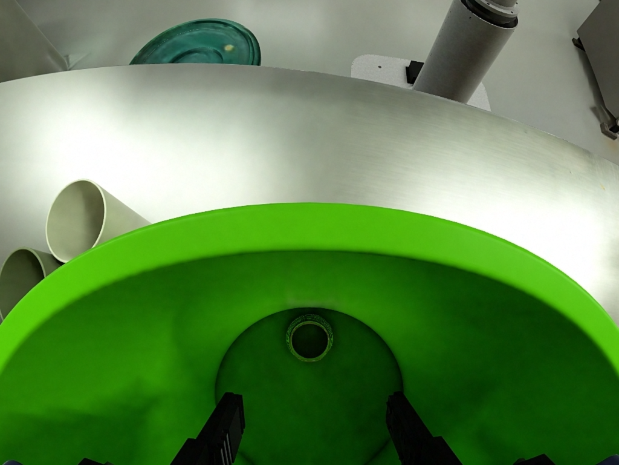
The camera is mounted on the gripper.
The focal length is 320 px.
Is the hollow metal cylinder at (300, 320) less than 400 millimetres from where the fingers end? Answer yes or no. yes
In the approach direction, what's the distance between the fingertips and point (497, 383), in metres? about 0.031 metres
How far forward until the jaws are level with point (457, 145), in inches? about 12.9 inches
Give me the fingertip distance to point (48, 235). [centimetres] about 31.4 centimetres
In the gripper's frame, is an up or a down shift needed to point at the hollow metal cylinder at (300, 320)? down
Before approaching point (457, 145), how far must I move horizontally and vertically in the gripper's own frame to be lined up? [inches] right by 8.8 inches, then up by 7.6 inches
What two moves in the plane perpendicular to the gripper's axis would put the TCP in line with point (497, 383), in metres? right by 0.105 metres, then down by 0.015 metres
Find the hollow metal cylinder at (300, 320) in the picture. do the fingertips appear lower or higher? lower
